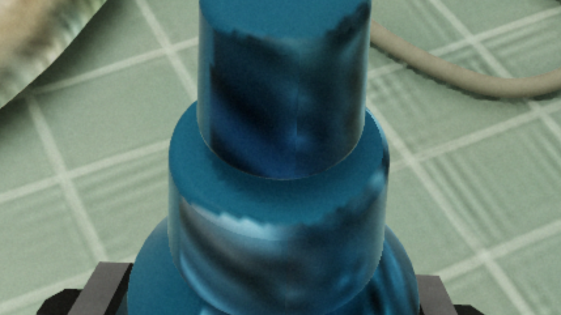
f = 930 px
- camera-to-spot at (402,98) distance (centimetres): 30.0
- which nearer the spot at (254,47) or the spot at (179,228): spot at (254,47)
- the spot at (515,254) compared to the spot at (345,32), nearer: spot at (345,32)
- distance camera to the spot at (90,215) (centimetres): 26.6
